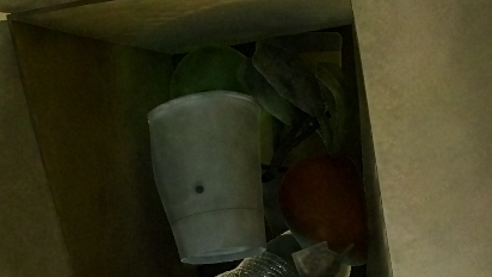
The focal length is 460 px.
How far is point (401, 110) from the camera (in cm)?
17.7
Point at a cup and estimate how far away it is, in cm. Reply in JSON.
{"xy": [227, 152], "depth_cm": 30.6}
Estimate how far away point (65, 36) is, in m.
0.271
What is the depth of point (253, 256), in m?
0.336
